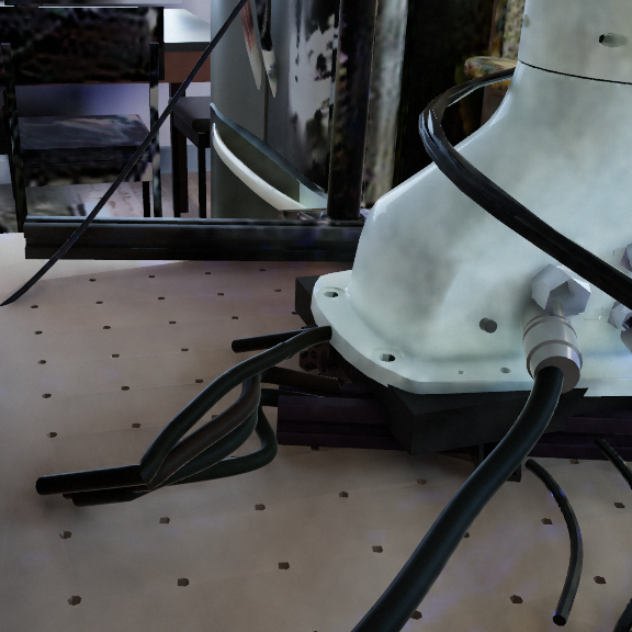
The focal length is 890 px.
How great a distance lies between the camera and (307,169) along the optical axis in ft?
4.758

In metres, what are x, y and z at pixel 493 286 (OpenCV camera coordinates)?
(0.084, -0.014, 0.423)

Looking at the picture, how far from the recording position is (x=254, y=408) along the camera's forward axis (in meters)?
0.399

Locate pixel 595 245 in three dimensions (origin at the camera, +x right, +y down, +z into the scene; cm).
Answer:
(13.2, -3.4, 42.4)

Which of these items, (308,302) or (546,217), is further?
(308,302)

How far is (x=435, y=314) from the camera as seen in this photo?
425mm

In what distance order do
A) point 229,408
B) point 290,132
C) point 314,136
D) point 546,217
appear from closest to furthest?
point 229,408 → point 546,217 → point 314,136 → point 290,132

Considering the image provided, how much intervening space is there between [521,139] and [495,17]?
2.841 feet

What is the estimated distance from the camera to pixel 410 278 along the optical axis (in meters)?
0.433

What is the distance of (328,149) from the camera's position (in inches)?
53.74

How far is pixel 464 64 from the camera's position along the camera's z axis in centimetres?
123.5

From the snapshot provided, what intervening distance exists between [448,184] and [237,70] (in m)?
1.419

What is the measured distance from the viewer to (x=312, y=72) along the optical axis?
4.556ft

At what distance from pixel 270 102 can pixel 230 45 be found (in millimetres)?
241

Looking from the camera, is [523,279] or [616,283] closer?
[616,283]

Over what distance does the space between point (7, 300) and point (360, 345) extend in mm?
251

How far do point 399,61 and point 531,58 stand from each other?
816mm

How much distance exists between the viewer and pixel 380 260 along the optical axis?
456 millimetres

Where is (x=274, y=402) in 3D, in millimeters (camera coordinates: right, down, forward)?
(-20, 42, 436)

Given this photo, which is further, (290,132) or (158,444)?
(290,132)

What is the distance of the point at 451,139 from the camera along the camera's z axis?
4.274 ft

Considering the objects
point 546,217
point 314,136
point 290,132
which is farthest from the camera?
point 290,132

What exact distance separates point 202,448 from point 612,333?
0.701 ft
